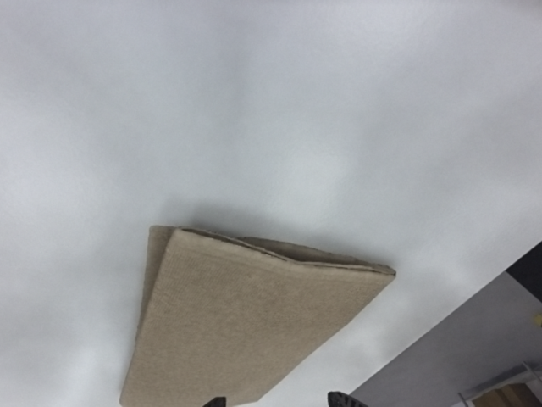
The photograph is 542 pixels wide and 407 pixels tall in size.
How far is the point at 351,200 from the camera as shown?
0.543 ft

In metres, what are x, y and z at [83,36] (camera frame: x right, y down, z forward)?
(-0.077, -0.068, 0.092)

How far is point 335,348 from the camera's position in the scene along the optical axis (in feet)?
1.032

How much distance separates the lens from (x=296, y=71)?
0.113 meters

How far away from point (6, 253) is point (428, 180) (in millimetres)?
288

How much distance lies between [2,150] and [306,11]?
0.160 metres

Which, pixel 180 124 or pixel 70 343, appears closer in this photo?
pixel 180 124

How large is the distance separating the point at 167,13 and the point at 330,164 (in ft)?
0.355

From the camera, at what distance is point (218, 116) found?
0.119 meters

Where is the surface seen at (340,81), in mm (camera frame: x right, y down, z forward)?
(34, -60, 119)

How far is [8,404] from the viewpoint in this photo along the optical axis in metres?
0.284

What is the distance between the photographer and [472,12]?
4.35 inches

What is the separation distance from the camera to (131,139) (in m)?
0.118

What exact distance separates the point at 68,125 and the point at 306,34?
120mm

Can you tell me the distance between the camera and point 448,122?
0.142m

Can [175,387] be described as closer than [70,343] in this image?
No

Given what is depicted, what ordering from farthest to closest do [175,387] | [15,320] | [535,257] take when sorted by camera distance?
[535,257], [175,387], [15,320]
